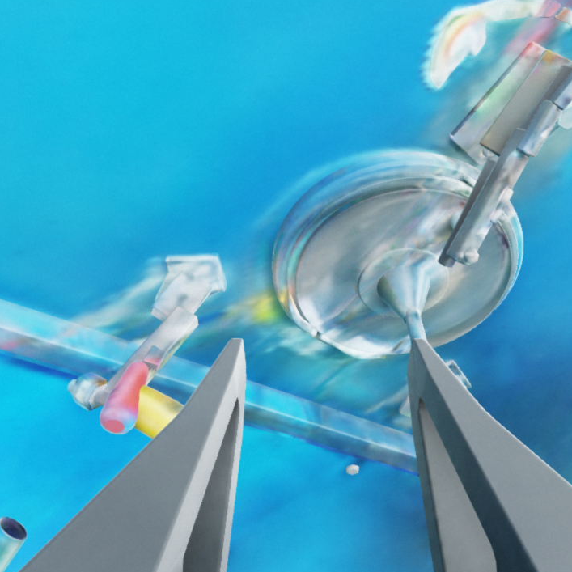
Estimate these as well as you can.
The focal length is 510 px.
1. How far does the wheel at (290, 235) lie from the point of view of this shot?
11.0 inches
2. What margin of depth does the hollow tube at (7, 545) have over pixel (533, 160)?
3.3 inches
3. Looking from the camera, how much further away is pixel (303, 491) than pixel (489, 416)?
13.2 inches
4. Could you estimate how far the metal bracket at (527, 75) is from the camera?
8.7 inches
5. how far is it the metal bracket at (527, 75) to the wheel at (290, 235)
5.5 inches
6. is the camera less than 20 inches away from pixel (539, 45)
yes
